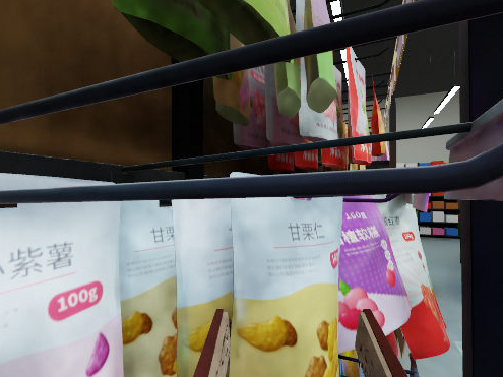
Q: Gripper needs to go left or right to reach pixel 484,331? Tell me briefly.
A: Right, as far as I can tell.
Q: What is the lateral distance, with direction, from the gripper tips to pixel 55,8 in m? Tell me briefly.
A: Should be 0.190 metres to the left.
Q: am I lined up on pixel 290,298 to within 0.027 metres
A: yep
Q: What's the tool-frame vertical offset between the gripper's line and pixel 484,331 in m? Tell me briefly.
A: 0.082 metres down in the wrist view.
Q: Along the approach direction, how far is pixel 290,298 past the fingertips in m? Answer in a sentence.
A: It's 0.036 metres.
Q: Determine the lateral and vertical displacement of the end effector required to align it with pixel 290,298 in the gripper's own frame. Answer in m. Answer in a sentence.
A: Move 0.001 metres to the right and 0.013 metres down.
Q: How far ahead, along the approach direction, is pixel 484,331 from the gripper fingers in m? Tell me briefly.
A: Around 0.075 metres forward.
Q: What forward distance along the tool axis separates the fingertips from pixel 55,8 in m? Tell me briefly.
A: Still 0.158 metres.
